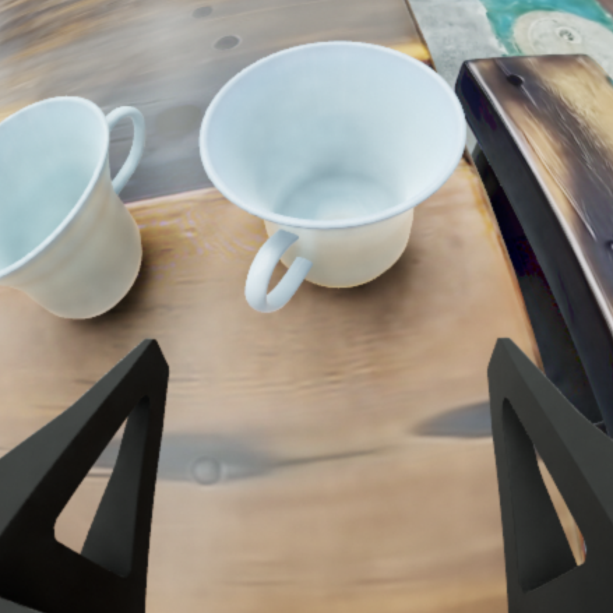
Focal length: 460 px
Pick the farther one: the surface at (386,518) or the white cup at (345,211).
white cup at (345,211)
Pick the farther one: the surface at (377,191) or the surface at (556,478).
surface at (377,191)
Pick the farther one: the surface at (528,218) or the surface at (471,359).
surface at (528,218)
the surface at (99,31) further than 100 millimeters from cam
yes
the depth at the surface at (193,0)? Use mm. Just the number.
305
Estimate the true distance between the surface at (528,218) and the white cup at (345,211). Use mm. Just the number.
515
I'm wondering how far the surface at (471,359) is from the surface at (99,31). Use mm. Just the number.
366
